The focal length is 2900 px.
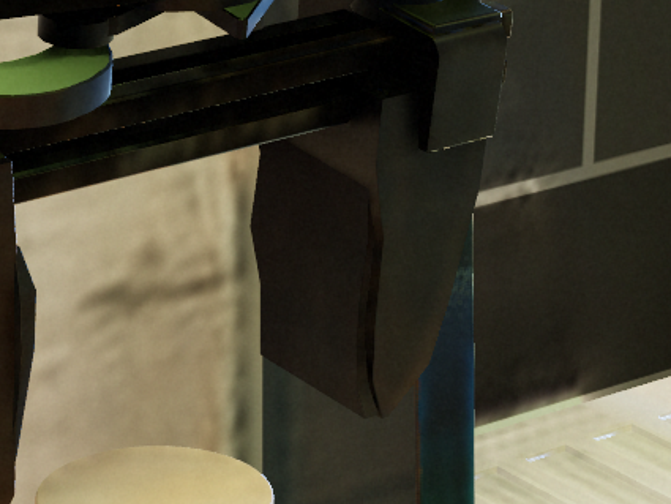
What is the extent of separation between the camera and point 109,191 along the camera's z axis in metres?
0.472

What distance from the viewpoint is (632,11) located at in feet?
1.899

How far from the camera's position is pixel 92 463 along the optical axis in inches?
14.00

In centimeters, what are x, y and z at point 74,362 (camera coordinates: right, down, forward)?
(-4.3, 1.8, 47.8)

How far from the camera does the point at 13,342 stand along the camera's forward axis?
0.316 m

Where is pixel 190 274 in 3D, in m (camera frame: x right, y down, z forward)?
(-0.024, 0.004, 0.487)

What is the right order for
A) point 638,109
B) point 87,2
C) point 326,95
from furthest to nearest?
1. point 638,109
2. point 326,95
3. point 87,2

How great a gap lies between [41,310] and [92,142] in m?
0.149

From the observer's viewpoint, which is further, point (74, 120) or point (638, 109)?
point (638, 109)

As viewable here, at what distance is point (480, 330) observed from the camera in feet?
1.900

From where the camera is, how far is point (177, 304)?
1.600 ft

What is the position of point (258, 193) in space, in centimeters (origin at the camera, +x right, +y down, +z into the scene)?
(-1.0, -0.7, 36.4)

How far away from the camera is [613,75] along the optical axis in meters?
0.581

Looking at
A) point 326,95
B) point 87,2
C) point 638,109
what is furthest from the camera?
point 638,109

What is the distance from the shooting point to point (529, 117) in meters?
0.570

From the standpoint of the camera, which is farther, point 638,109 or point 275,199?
point 638,109

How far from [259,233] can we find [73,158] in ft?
0.154

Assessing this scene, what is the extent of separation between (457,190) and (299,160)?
20 mm

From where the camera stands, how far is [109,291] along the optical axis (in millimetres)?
478

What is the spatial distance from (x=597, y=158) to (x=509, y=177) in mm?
23

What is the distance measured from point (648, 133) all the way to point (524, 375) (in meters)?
0.055
